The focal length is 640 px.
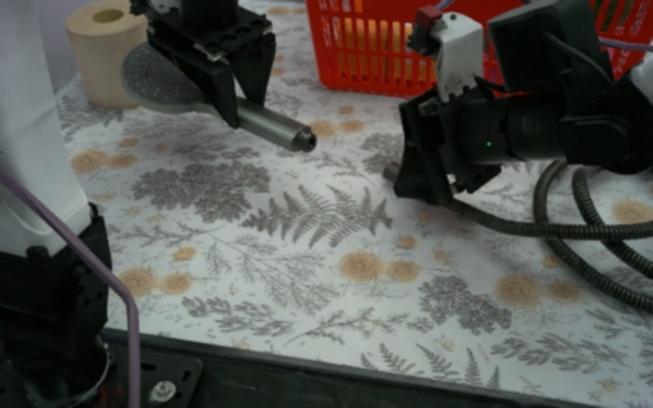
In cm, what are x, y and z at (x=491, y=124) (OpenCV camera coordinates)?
(13.6, -6.6, 52.7)

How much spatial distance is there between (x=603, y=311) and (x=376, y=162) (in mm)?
294

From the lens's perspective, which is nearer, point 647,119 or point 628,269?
point 647,119

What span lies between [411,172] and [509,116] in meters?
0.13

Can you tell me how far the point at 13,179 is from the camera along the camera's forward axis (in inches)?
14.41

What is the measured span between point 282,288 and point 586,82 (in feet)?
1.03

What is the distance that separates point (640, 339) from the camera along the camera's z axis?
54.0cm

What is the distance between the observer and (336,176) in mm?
722

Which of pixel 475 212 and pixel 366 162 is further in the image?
pixel 366 162

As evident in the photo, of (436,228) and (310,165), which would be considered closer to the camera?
(436,228)

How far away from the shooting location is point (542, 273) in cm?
60.1

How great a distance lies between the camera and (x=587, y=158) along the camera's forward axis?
1.457 feet

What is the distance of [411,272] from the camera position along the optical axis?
0.61 metres

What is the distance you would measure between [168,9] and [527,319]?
45.5 centimetres

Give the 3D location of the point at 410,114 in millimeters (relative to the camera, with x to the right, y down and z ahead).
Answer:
(73, -78, 557)

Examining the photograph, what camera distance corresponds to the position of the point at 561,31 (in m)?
0.45

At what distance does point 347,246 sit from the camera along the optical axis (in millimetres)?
636
